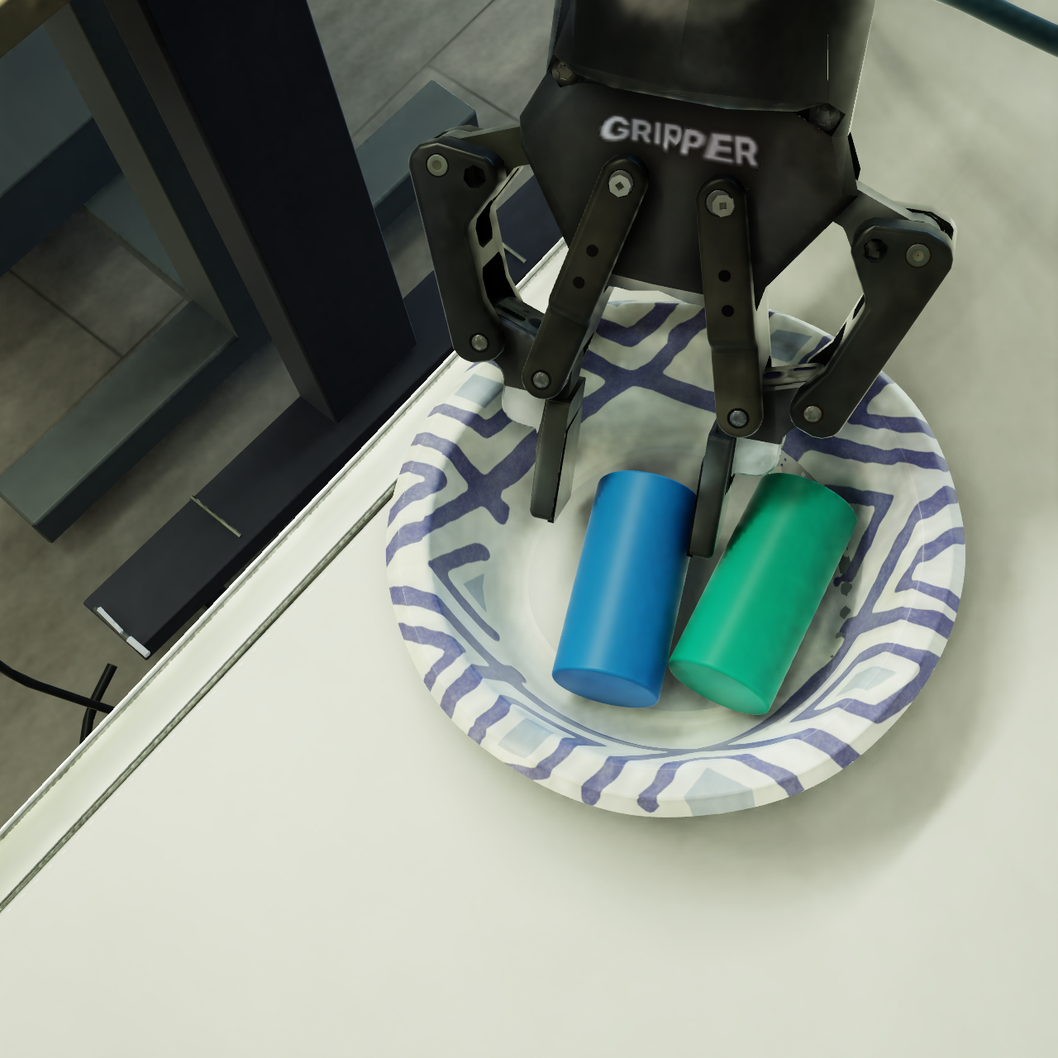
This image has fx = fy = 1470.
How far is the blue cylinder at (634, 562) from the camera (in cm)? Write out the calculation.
Actual size ~ 6.5 cm
Edge pixels: (601, 702), (655, 474)
Size in pixels = sqrt((655 - 601)**2 + (702 - 474)**2) = 234 px
Depth = focal length * actual size / size in pixels = 1470 * 6.5 / 234 = 40.8 cm
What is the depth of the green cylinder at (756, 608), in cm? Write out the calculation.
Actual size ~ 6.7 cm
Edge pixels: (711, 700), (819, 483)
Size in pixels = sqrt((819 - 711)**2 + (700 - 483)**2) = 242 px
Depth = focal length * actual size / size in pixels = 1470 * 6.7 / 242 = 40.7 cm
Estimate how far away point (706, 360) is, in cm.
43.1
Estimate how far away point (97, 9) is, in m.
1.007
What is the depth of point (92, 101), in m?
1.130
